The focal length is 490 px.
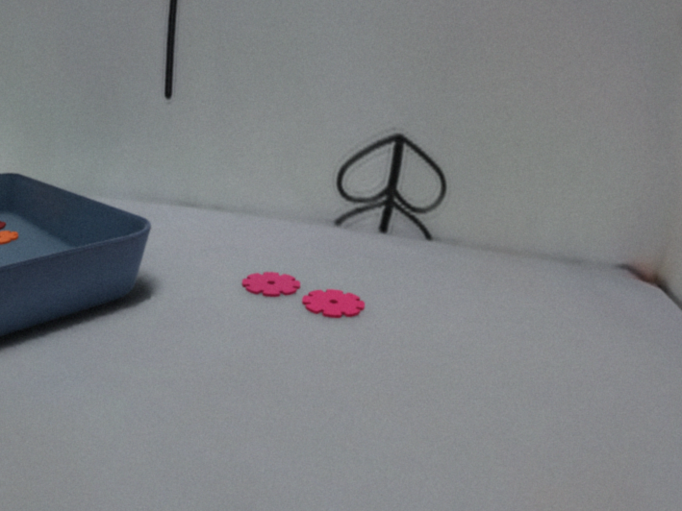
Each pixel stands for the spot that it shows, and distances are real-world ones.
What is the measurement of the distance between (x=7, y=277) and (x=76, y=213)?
0.138 meters

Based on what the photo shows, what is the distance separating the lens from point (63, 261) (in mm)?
194

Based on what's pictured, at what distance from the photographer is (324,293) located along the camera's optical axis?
0.270 metres

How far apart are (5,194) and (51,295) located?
257 millimetres

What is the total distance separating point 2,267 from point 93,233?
11.8cm

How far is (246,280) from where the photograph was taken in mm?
276

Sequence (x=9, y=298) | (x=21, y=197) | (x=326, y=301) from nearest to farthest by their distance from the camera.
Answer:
(x=9, y=298), (x=326, y=301), (x=21, y=197)

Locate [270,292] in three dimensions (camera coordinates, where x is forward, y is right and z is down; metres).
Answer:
(0.264, -0.038, 0.020)

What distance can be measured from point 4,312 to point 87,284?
44 mm

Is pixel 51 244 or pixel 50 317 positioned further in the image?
pixel 51 244

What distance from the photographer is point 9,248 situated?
0.941 ft

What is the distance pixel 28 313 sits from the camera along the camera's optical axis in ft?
0.622

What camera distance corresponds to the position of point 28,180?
13.83 inches

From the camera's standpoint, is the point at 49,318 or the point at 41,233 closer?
the point at 49,318

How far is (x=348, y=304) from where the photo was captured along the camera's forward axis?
0.258 metres

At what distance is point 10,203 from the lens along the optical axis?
0.370 meters

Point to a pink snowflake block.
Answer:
(351, 306)

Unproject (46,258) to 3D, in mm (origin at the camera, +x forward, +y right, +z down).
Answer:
(185, -128, 1)
